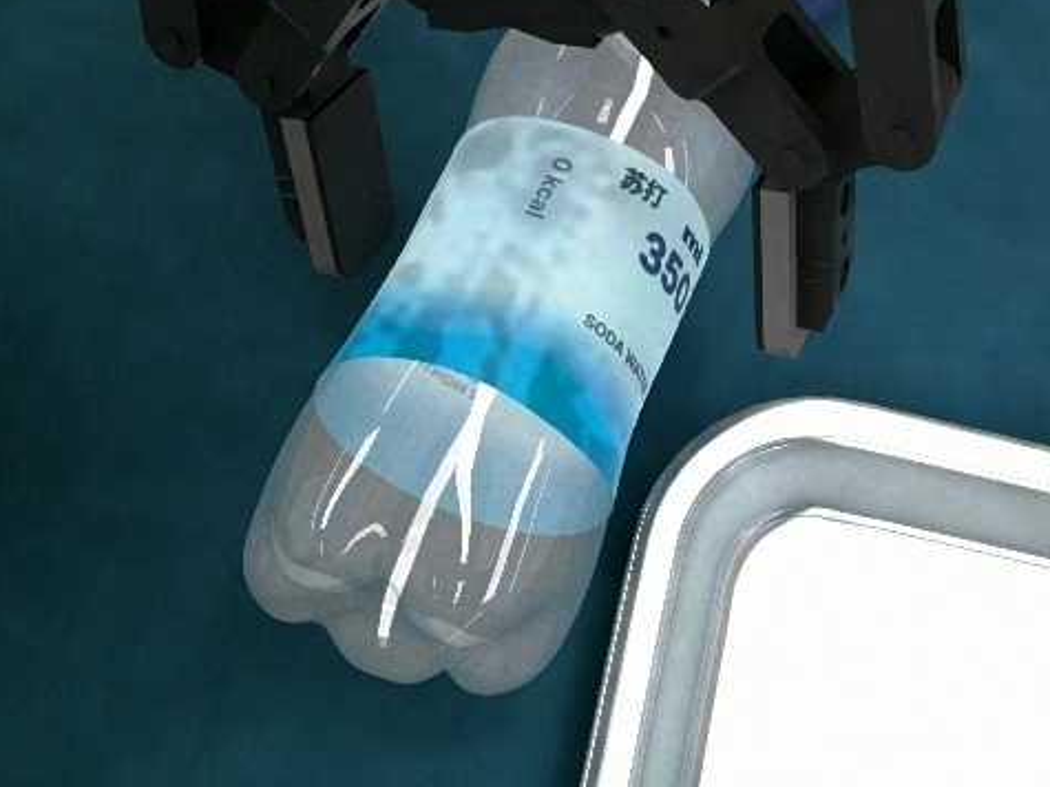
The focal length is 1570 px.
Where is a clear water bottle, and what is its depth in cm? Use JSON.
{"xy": [480, 487], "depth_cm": 25.7}
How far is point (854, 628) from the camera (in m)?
0.317
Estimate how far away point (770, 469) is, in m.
0.318
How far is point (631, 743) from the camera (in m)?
0.282
